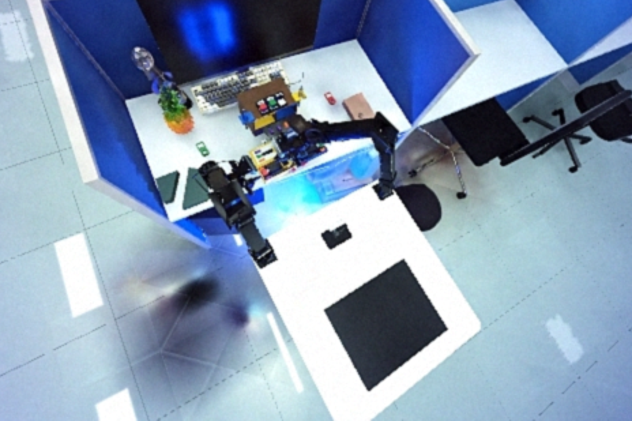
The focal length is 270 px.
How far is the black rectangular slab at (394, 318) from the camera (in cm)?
109.7
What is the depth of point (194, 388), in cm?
152.3
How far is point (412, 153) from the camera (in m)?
2.207
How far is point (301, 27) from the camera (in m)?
1.073
